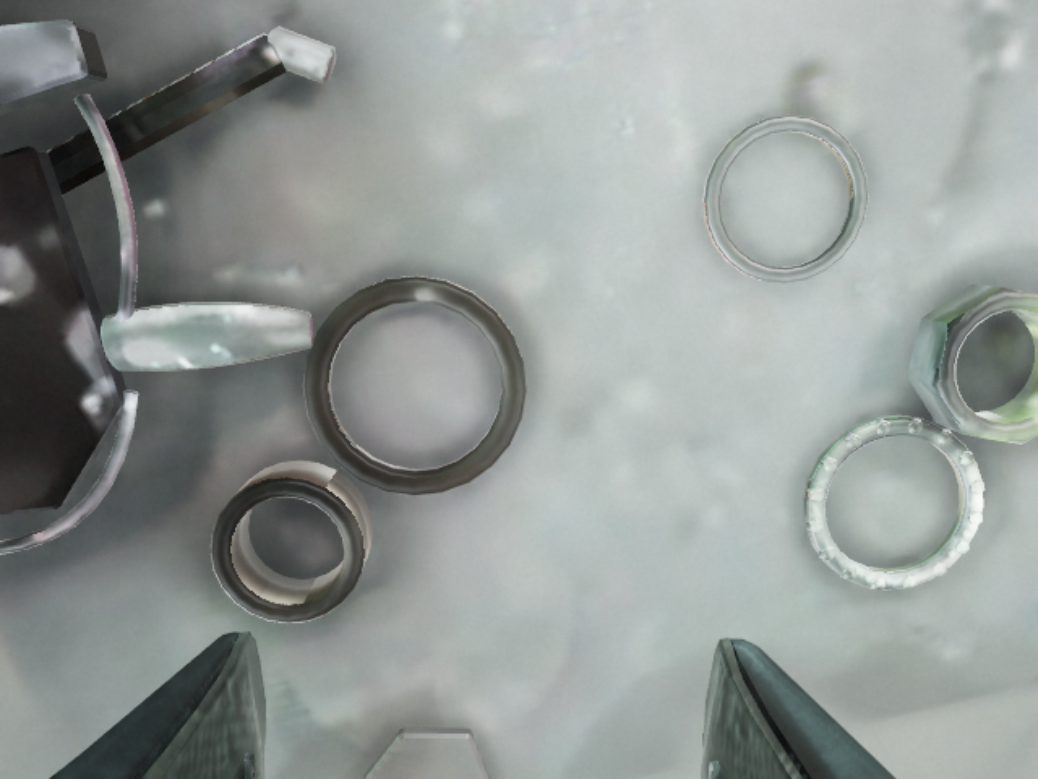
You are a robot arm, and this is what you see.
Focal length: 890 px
Prompt: Would a ruler show the thin ring at (764, 271) as wider than 50 mm?
Response: no

Prompt: how wide the notched metal ring at (949, 447) is (millimetres)?
Response: Around 37 mm, I'd say.

Prompt: Tell me the width of the short hollow cylinder at (302, 604) in the real world. Report lengths in millimetres.
Response: Maybe 29 mm.

Prompt: From where this photo was taken, how far away is the hex nut at (939, 365) (millimetres)?
Response: I'd estimate 173 mm.

Prompt: Width of the dark ring at (320, 357) greater than 81 mm?
Response: no

Prompt: What's the z-distance of the dark ring at (320, 357) from the camera (millimetres)?
Response: 176 mm or so.

